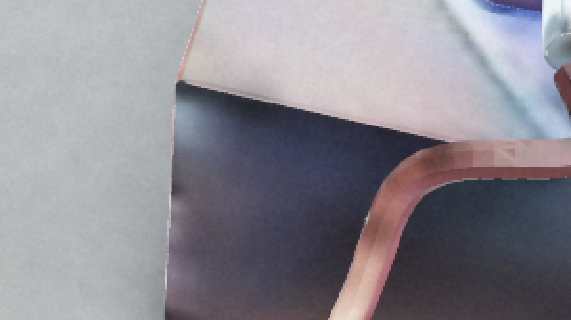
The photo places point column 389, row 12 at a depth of 21.3 centimetres.
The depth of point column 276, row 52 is 20.4 centimetres.
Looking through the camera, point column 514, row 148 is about 16.4 centimetres away.
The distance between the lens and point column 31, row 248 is 28.1 centimetres.
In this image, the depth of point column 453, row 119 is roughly 19.9 centimetres.
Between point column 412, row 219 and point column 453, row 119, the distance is 2.5 centimetres.
